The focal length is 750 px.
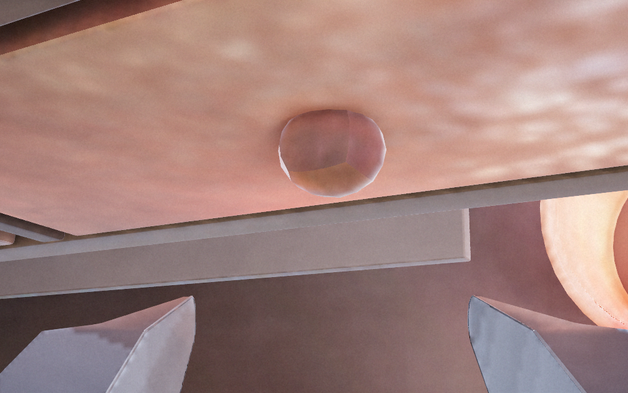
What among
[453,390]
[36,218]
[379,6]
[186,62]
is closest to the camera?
[379,6]

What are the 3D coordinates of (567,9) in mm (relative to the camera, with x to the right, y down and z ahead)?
(50, -37, 149)

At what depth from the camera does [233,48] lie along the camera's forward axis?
0.17 metres

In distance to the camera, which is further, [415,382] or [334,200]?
[415,382]

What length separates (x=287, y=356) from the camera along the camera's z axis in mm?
845

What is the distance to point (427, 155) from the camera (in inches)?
9.04

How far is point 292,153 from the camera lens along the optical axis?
0.649 feet

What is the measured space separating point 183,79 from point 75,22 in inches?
1.17

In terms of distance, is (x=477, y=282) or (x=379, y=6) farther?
(x=477, y=282)

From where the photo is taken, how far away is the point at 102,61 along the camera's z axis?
17.5cm

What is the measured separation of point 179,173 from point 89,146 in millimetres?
33

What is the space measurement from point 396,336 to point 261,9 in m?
0.67

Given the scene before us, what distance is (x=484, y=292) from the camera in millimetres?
755

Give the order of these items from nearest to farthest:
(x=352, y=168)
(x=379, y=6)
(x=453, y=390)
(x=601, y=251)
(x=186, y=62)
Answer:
(x=379, y=6) < (x=186, y=62) < (x=352, y=168) < (x=601, y=251) < (x=453, y=390)

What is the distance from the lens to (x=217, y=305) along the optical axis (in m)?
0.91

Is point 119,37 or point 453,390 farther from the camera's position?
point 453,390

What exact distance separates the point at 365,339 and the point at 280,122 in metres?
0.62

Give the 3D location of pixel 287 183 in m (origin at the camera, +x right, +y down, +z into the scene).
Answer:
(-0.009, -0.004, 0.260)

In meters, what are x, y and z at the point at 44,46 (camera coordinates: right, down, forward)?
(-0.061, -0.034, 0.169)

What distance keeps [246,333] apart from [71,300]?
0.30 meters

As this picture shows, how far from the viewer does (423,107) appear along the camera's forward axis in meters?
0.20

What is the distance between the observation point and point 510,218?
0.76 meters
